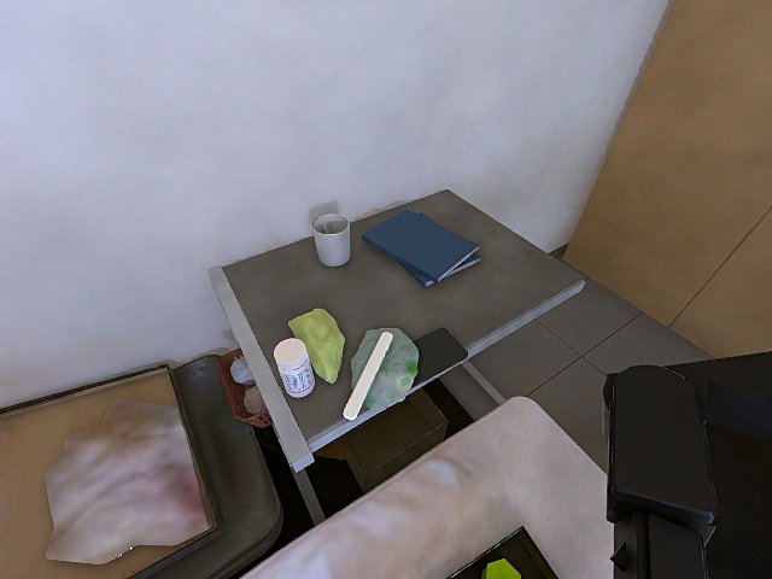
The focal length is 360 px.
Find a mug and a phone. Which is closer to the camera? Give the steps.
Mug: at (337, 246), depth ≈ 72.1 cm
Phone: at (438, 345), depth ≈ 60.2 cm
Comparison: 60.2 < 72.1
Answer: phone
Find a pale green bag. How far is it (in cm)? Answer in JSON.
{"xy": [399, 369], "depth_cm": 55.6}
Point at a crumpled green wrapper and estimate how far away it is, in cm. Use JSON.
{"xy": [322, 327], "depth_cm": 59.3}
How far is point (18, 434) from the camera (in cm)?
67.3
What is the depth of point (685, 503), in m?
0.333
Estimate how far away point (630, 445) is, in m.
0.383
